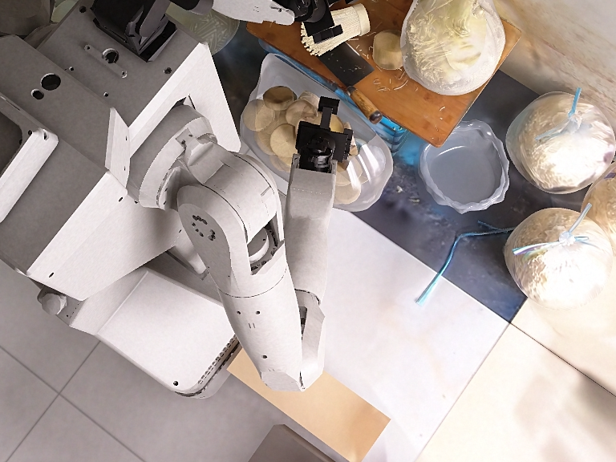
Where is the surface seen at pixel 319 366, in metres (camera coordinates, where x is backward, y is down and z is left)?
(-1.473, 0.238, -0.020)

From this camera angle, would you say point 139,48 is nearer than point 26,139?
No

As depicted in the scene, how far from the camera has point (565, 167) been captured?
201.6 cm

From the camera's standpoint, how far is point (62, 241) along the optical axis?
98.8 cm

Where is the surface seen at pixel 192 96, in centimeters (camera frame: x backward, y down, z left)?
(-116.2, -18.6, 16.1)

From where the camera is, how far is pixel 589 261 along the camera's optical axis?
1.93 meters

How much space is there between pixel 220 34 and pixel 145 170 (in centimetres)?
114.0

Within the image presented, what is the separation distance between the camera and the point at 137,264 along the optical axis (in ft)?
4.66

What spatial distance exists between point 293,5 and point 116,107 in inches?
26.29

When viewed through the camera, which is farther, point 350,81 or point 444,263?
point 444,263

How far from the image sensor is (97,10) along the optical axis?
41.02 inches

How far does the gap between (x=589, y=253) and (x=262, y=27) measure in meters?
0.93

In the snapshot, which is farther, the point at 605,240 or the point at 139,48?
the point at 605,240

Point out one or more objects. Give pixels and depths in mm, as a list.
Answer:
- dark cleaver (346, 64): 1972 mm
- large clear plastic bag (439, 76): 1829 mm

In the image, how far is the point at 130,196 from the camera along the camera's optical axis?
1.18m

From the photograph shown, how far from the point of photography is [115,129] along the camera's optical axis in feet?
3.30

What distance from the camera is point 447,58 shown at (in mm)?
1843

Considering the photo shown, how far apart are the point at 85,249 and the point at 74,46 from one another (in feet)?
0.92
